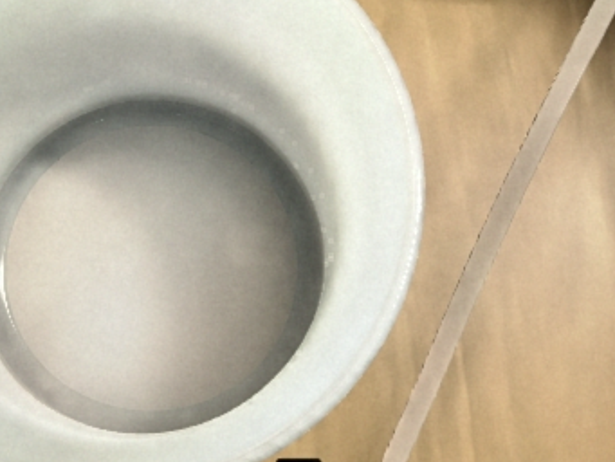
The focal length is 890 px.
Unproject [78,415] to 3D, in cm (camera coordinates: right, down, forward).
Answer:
(-5.3, 4.3, 20.4)

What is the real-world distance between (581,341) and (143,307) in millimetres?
108

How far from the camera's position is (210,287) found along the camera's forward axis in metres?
0.216

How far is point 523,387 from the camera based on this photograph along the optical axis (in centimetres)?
22.7

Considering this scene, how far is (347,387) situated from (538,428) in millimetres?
111

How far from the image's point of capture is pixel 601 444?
22.6 cm

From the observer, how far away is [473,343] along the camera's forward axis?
227mm

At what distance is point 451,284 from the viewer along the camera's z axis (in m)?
0.230

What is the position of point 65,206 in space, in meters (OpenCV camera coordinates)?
(-0.060, -0.006, 0.215)

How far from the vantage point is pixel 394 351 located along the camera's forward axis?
0.225 meters

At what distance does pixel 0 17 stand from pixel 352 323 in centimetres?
7.9

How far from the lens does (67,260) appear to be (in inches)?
8.37

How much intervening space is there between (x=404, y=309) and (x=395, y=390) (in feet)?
0.065

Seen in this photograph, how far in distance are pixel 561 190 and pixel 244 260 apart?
0.085m

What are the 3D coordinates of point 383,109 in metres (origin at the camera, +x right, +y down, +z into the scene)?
(0.012, -0.019, 0.142)

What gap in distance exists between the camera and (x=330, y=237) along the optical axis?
184 mm

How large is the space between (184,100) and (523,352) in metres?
0.104

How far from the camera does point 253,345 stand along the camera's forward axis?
21.5 cm
